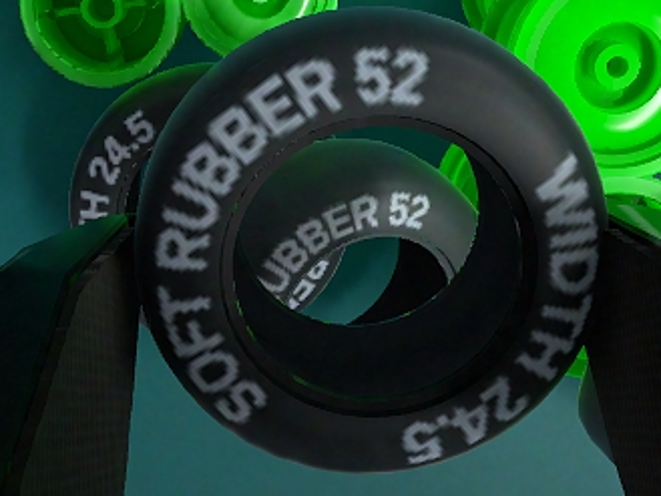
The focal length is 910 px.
width (the black rubber tire at (459, 83)): 4.6 centimeters.
range to the black rubber tire at (459, 83): 8.5 centimeters.
